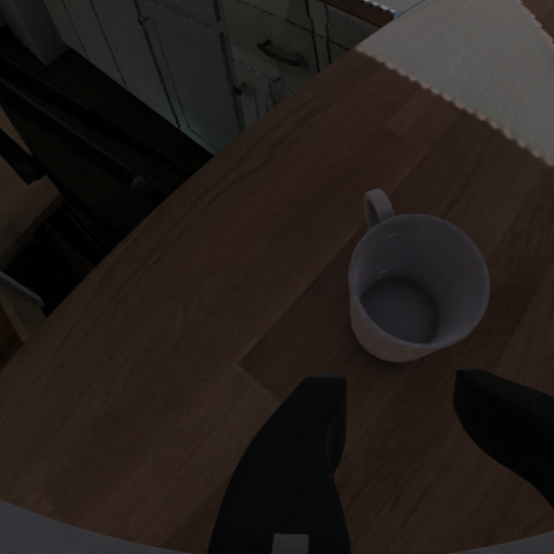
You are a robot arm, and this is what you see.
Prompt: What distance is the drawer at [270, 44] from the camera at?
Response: 68.8 cm

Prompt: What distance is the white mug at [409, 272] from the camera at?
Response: 29.1 cm

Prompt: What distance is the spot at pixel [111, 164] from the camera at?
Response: 45.7 cm

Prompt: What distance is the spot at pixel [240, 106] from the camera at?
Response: 97.2 cm

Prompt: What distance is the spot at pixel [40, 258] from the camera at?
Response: 113.9 cm

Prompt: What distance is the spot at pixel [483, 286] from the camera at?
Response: 21.3 cm

